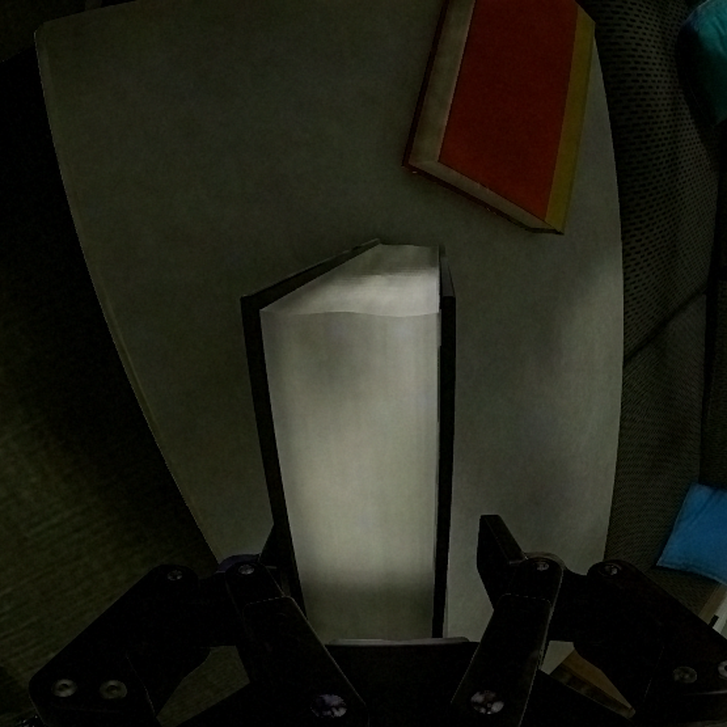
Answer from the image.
Aligning with pixel <427, 228>. Lateral correction? Vertical correction? Tell me briefly. -> You'd go 3.6cm to the right and 14.6cm up.
how far sideways is pixel <408, 118> from the tool tip
Tell me briefly. -> From here, 2.0cm to the right.
Robot self-check: advance 11cm in gripper direction; still short of pixel <427, 228>? Answer yes or no. -> yes
